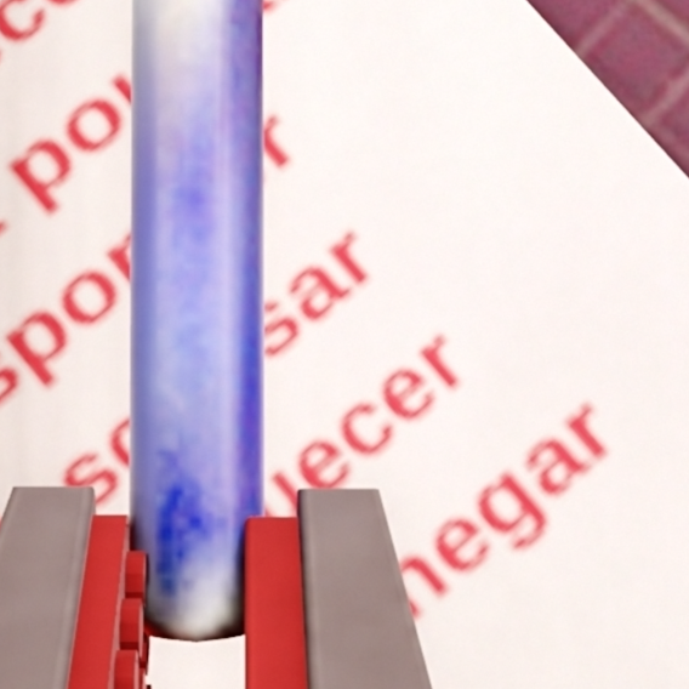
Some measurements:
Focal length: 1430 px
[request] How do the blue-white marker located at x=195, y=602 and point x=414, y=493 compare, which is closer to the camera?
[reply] the blue-white marker located at x=195, y=602
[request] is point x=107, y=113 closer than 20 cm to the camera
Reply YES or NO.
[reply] YES
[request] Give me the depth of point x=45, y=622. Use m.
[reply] ~0.072 m
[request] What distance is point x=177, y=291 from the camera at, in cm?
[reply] ~8.0 cm
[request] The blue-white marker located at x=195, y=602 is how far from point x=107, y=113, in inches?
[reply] ~2.9 in
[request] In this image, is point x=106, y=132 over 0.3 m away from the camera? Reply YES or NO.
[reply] NO
